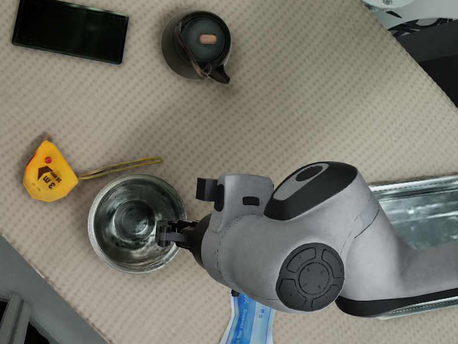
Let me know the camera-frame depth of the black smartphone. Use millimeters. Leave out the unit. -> 1087
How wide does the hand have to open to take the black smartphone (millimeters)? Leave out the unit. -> 74
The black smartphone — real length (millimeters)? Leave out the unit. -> 155
